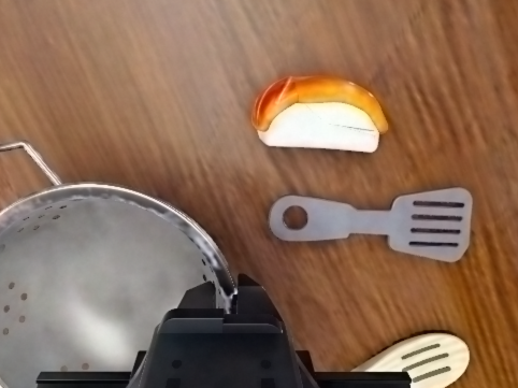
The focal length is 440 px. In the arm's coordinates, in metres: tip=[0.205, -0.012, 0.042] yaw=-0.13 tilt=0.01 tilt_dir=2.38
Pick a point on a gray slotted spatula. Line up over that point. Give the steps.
Gray slotted spatula: at (329, 212)
Going straight down, the gripper lands at: (227, 234)
Error right in the image ~ 0.050 m
Error up in the image ~ 0.014 m
Image right, in the arm's axes = (cos(yaw), sin(yaw)) = (cos(-0.13), sin(-0.13)) = (0.992, -0.130)
Image up, in the arm's axes = (-sin(yaw), cos(yaw)) = (0.130, 0.992)
Move = error right * image right + error up * image up = 0.050 * (0.992, -0.130) + 0.014 * (0.130, 0.992) = (0.051, 0.007) m
New position = tip + move = (0.205, -0.012) + (0.051, 0.007) = (0.256, -0.005) m
Length of the move = sqrt(0.051**2 + 0.007**2) = 0.051 m
Lined up already (within 0.02 m)? 0.051 >= 0.02, so no
